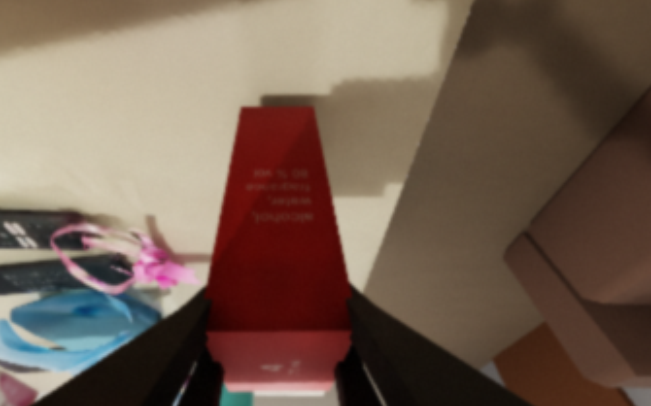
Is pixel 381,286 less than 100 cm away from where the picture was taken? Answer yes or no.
No

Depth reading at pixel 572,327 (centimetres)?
From the lens, pixel 572,327 is about 127.2 cm away.

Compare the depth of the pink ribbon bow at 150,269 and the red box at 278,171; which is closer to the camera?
Looking at the pink ribbon bow at 150,269 and the red box at 278,171, the camera sits closer to the red box.

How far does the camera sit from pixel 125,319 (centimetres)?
The camera's distance to pixel 125,319 comes out to 34.9 cm.

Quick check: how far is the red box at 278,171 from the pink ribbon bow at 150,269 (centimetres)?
The 3D distance between the red box at 278,171 and the pink ribbon bow at 150,269 comes to 21.0 cm.

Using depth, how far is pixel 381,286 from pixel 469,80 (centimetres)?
As the crow flies, pixel 381,286 to pixel 469,80 is 116.9 cm.

